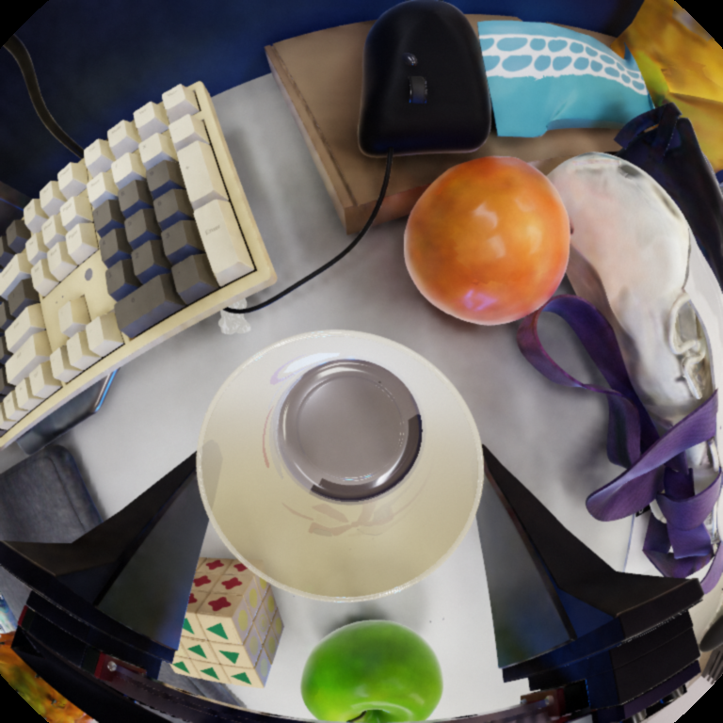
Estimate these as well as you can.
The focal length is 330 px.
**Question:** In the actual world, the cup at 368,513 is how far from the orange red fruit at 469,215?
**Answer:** Roughly 12.9 centimeters

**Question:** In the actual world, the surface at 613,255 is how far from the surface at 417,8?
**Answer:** Roughly 15.1 centimeters

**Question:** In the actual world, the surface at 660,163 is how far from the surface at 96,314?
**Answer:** Roughly 31.5 centimeters

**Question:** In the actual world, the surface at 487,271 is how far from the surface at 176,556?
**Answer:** Roughly 13.5 centimeters

